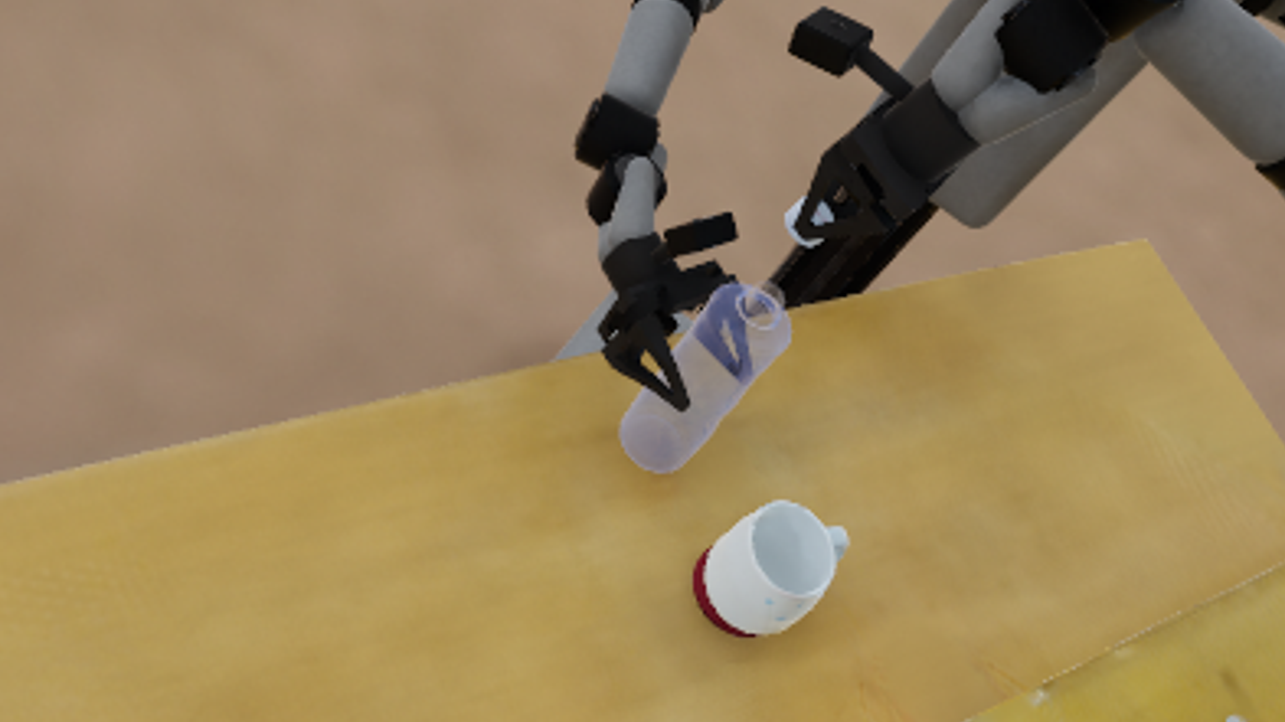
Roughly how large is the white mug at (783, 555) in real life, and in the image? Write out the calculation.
True size ≈ 11.4 cm
Edges: (722, 617), (820, 519)
Size in the image = √((820 - 722)² + (617 - 519)²) = 139 px
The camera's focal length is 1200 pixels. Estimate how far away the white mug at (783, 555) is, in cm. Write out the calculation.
Depth = focal length · true size / size in the image = 1200 · 11.4 / 139 = 98.4 cm
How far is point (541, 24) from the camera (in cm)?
242.9
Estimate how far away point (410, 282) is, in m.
2.025
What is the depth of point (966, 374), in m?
1.284
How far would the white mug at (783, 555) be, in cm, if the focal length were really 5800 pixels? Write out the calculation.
Depth = focal length · true size / size in the image = 5800 · 11.4 / 139 = 475.7 cm
